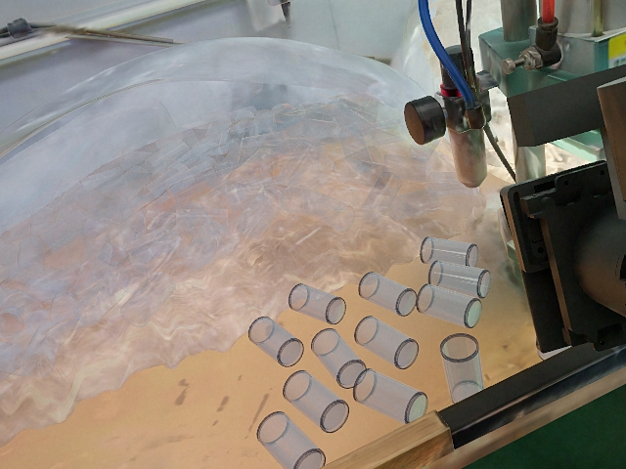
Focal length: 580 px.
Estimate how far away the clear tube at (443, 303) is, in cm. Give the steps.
Actual size ~ 6.2 cm
Edge pixels: (416, 295), (480, 315)
Apparent size = sqrt((480 - 416)**2 + (315 - 295)**2) = 67 px
Depth = focal length * actual size / apparent size = 580 * 6.2 / 67 = 53.7 cm
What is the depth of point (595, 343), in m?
0.323
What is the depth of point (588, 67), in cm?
40.4
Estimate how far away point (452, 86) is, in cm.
51.4
